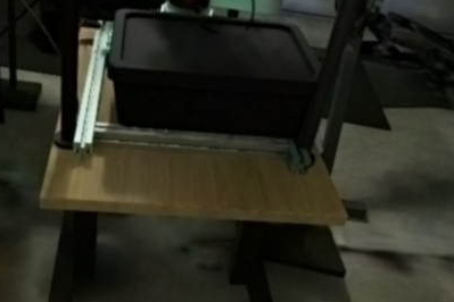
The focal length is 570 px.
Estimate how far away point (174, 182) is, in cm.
118.4
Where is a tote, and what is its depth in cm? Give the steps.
Location: (244, 91)
Edges: (107, 66), (316, 83)
Span in the image = √((316 − 107)² + (83 − 66)²) = 210 px
Actual span ≈ 43.2 cm
Distance = focal length × actual span / span in the image = 570 × 43.2 / 210 = 117.3 cm
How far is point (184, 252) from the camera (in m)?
2.10
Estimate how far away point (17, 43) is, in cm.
331.4
